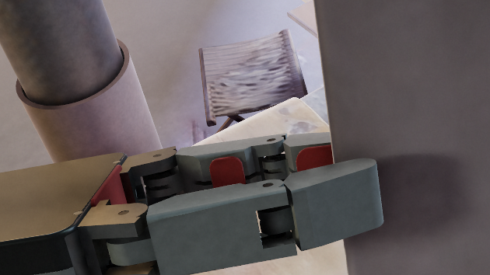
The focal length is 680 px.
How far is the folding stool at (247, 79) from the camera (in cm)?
173.7
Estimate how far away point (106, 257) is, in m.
0.365
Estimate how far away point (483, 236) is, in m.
0.389
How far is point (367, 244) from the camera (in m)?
0.399
